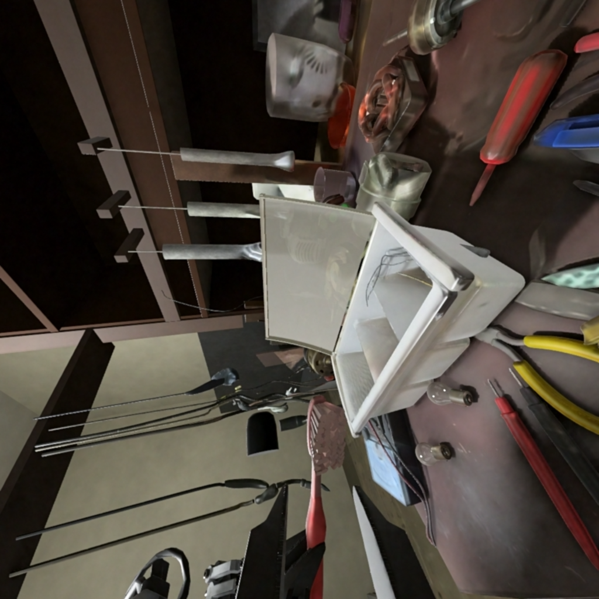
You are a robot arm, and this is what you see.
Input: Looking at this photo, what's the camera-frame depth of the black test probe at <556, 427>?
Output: Around 166 millimetres.
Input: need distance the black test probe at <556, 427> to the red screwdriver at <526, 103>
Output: roughly 234 millimetres
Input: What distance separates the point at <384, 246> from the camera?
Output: 256 millimetres.
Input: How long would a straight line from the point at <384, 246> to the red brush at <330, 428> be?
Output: ~207 millimetres
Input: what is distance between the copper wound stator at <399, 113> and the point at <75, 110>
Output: roughly 787 millimetres
